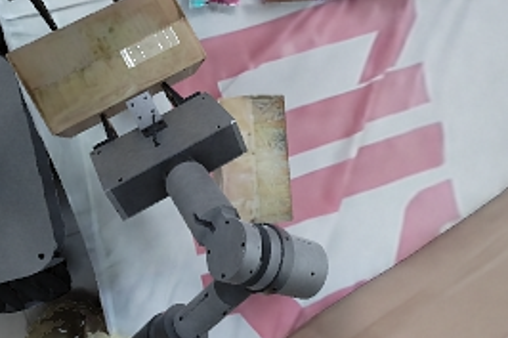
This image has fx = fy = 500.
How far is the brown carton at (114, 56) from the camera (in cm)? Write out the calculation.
Actual size ~ 20.9 cm
Opposite edges: (30, 99), (187, 21)
Size in pixels = sqrt((187 - 30)**2 + (99 - 21)**2) = 175 px
Distance from the camera = focal length * actual size / size in pixels = 500 * 20.9 / 175 = 59.7 cm
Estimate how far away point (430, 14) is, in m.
1.05
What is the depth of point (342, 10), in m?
1.01
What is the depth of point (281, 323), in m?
0.97
